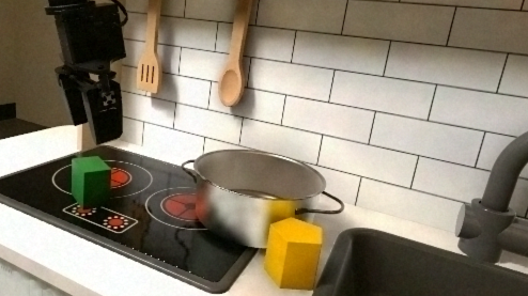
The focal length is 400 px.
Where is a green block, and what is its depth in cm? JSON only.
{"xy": [98, 187], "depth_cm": 36.8}
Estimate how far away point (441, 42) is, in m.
0.382
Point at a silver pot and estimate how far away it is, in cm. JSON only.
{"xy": [277, 189], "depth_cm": 41.9}
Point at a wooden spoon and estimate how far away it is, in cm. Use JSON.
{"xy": [235, 74], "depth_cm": 46.8}
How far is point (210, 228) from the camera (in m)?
0.341
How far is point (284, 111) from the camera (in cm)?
46.7
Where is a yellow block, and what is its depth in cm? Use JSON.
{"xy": [295, 255], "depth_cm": 28.4}
